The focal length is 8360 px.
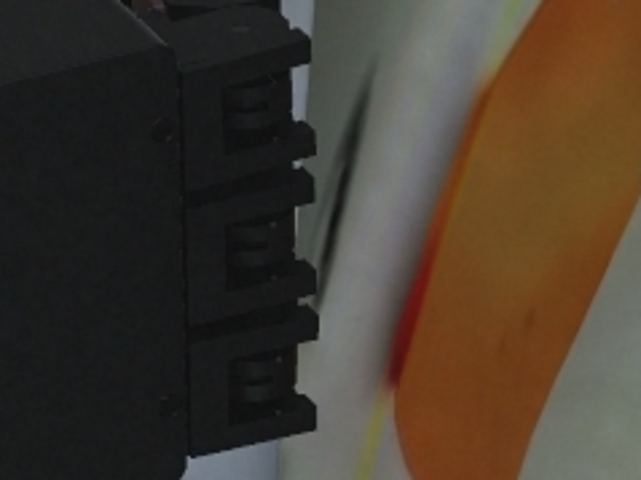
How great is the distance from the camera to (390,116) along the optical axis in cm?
197.8

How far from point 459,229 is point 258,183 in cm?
12.1

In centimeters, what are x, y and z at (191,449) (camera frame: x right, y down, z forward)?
(-2.7, 4.5, 178.2)

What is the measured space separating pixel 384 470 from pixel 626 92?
0.426ft

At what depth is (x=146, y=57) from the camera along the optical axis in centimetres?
173.6

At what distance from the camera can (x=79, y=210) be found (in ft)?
5.72

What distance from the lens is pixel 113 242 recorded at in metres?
1.75

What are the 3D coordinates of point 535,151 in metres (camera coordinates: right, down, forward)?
(0.047, -0.019, 1.842)

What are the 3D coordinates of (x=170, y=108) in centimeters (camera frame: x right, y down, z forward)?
(-3.1, -2.7, 174.4)

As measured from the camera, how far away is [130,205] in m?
1.75

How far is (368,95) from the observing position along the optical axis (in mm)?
2004

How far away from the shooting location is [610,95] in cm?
180.7

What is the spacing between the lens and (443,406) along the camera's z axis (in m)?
1.85

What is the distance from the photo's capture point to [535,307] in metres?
1.79
